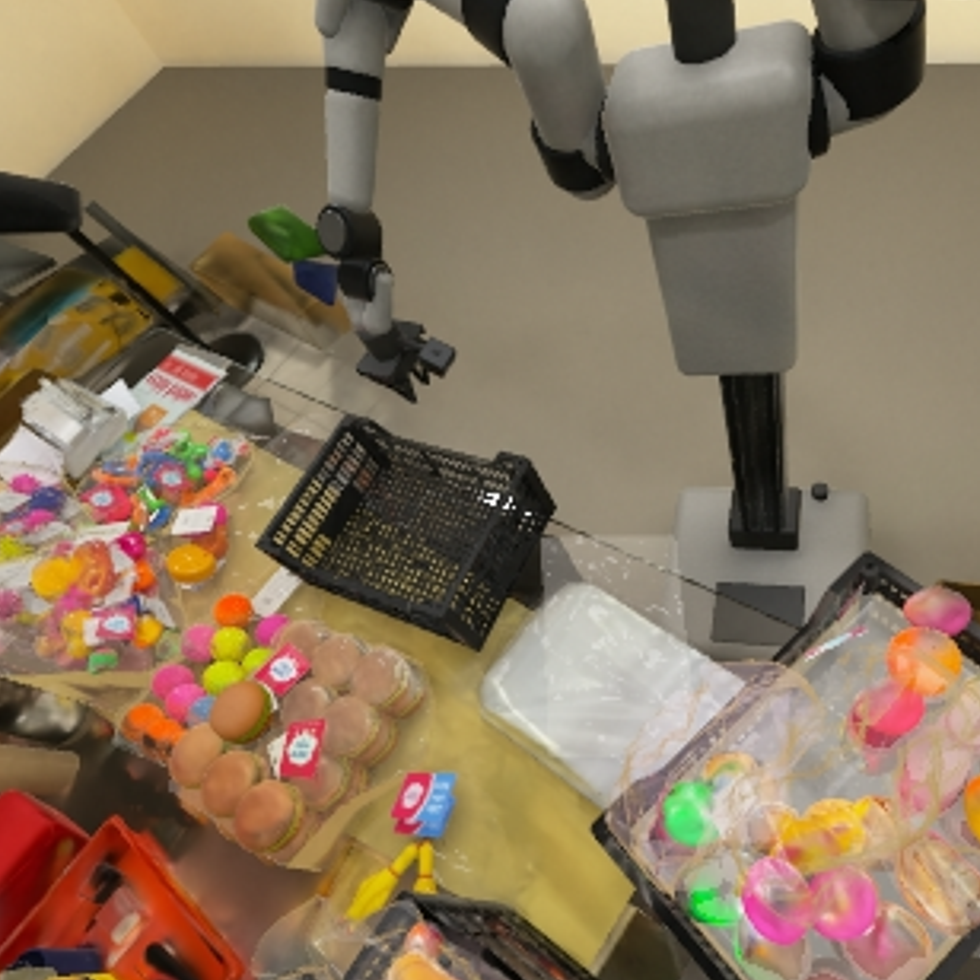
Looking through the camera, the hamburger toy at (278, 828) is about 34.2 inches away.
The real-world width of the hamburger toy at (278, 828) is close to 3.4 inches.
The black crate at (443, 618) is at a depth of 37.8 inches.
